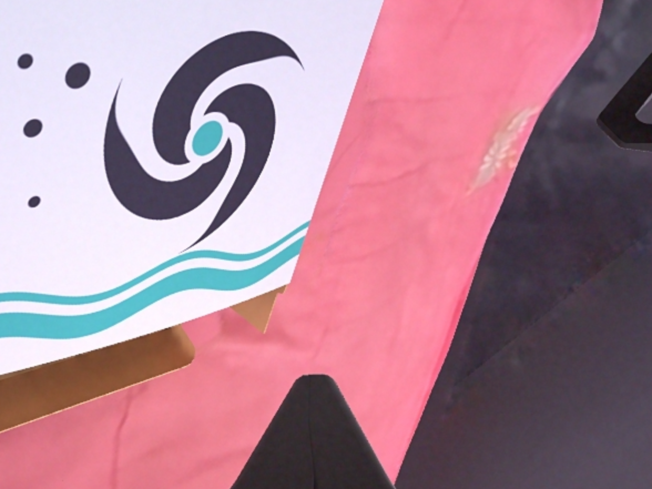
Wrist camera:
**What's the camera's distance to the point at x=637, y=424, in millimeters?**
about 775 mm

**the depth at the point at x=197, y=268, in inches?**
about 11.8 in

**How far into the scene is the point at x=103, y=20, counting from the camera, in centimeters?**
about 21.8 cm

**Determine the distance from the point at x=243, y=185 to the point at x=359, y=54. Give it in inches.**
about 2.4 in

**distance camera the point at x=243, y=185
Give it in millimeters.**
about 294 mm

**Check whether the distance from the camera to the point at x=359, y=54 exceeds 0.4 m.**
no

